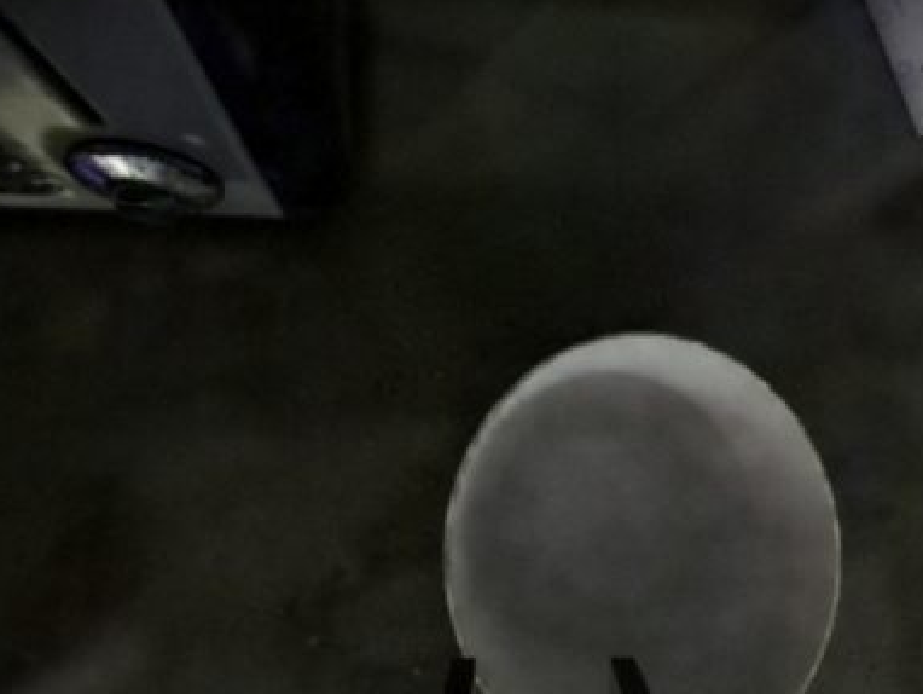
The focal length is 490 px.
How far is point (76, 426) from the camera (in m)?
0.215
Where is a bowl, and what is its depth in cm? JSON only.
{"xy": [663, 547], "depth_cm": 26.0}
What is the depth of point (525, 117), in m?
0.287
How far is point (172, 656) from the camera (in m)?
0.209
